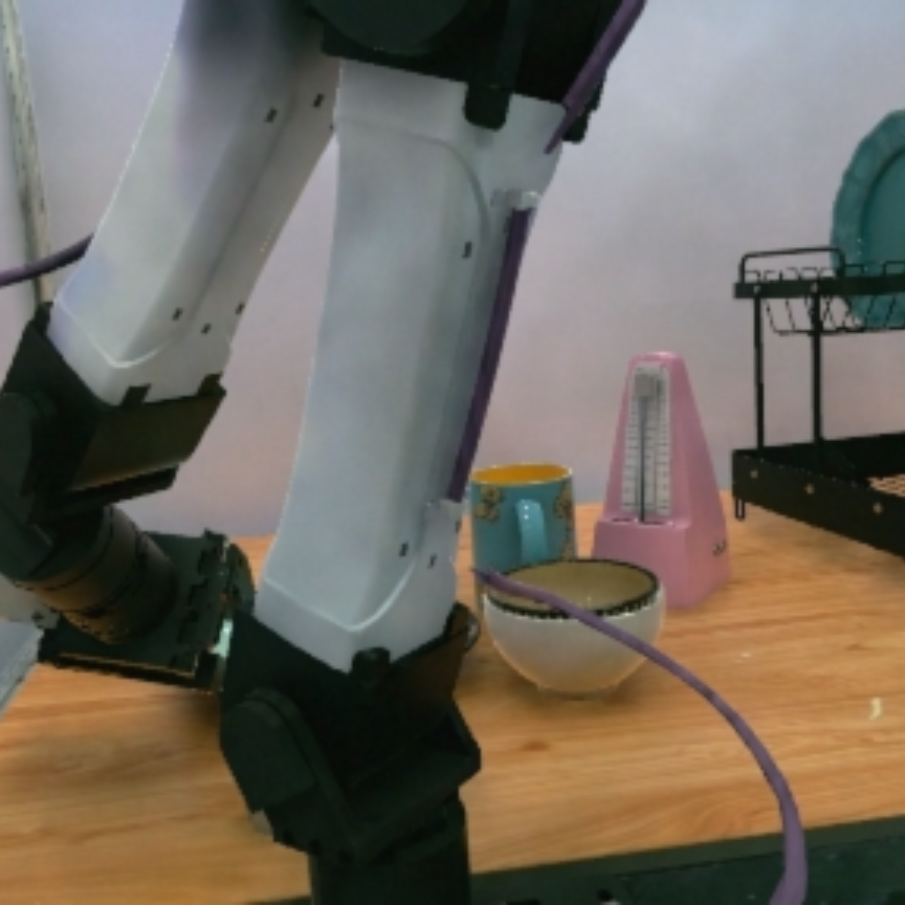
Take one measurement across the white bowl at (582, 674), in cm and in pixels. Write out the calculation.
Physical size ≈ 9.3 cm
Edges: (484, 618), (617, 684)
Apparent size = √((617 - 484)² + (684 - 618)²) = 148 px
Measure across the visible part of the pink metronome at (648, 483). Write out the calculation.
Physical size ≈ 9.1 cm
Edges: (606, 488), (716, 476)
Apparent size = √((716 - 606)² + (488 - 476)²) = 111 px
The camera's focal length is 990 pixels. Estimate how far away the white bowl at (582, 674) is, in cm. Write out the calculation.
Depth = focal length × physical size / apparent size = 990 × 9.3 / 148 = 62.2 cm
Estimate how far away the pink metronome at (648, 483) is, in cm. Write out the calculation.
Depth = focal length × physical size / apparent size = 990 × 9.1 / 111 = 81.2 cm
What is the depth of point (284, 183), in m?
0.361
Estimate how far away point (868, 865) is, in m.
0.442
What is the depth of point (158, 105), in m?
0.354
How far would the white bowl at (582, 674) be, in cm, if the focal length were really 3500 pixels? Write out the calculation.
Depth = focal length × physical size / apparent size = 3500 × 9.3 / 148 = 219.9 cm
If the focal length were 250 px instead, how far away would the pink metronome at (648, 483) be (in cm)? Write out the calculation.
Depth = focal length × physical size / apparent size = 250 × 9.1 / 111 = 20.5 cm
